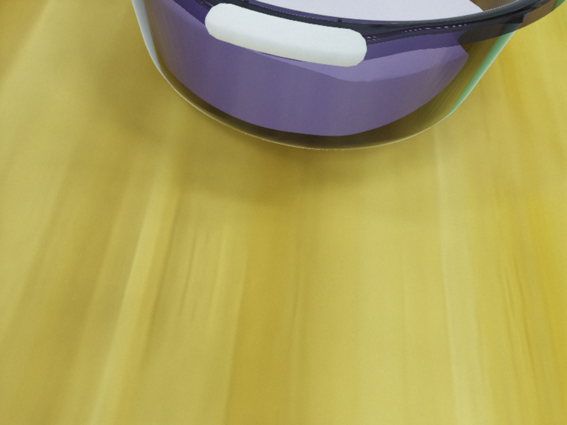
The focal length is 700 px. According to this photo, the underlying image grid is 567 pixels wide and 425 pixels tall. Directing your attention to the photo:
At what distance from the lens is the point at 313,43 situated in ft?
1.246

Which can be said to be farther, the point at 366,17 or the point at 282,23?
the point at 366,17

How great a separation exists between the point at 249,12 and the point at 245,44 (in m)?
0.019

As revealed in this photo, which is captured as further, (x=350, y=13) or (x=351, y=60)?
(x=350, y=13)

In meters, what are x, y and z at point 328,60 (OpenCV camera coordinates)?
(0.025, -0.083, 0.384)

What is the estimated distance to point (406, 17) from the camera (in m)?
0.485

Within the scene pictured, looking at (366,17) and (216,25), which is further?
(366,17)

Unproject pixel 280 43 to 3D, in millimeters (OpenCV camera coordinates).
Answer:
(-2, -92, 380)

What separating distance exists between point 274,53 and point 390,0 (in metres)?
0.149

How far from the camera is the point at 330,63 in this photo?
386mm

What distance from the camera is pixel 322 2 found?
0.507 m

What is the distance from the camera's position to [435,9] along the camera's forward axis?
19.32 inches

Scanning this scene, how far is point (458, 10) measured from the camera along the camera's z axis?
0.491 metres

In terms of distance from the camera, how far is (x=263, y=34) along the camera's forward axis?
38.0 cm

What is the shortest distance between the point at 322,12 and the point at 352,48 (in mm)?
128

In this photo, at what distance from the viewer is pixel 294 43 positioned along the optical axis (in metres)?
0.379

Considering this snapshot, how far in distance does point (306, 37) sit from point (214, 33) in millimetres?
52
